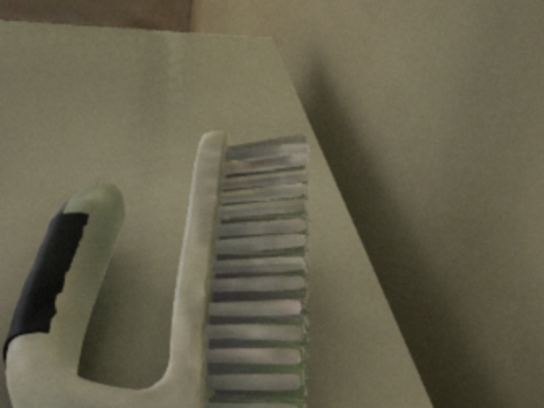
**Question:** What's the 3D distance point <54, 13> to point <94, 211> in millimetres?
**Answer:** about 692 mm

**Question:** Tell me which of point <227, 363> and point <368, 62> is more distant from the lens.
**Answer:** point <368, 62>

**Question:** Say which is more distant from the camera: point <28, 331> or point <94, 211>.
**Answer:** point <94, 211>

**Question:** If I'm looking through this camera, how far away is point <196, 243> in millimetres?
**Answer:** about 204 mm

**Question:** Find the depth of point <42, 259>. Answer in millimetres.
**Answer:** about 217 mm

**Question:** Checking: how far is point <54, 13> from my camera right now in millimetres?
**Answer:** about 883 mm

